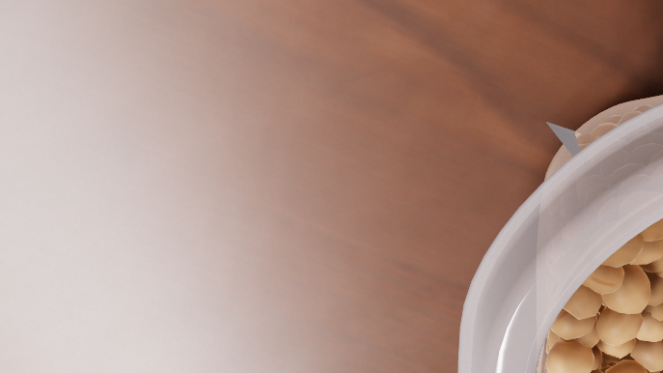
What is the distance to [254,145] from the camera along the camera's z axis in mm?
189

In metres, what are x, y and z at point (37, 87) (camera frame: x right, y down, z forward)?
(-0.059, -0.020, 0.188)

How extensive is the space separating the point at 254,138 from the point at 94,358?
0.069 meters

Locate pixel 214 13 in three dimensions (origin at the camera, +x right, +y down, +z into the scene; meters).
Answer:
(-0.023, -0.034, 0.179)

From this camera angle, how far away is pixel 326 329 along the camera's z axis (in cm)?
20.5

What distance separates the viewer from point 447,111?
18.3 centimetres

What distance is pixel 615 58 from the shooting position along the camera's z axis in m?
0.176

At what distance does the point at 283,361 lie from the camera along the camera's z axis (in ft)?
0.687

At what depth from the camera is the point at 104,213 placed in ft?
0.649

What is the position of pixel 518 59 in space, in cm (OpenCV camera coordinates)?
(3.8, -2.6, 17.8)

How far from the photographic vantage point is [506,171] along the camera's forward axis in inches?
7.36

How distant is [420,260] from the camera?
0.645 feet

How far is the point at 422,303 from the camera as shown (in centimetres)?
20.1

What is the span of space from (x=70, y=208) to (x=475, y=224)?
0.288ft
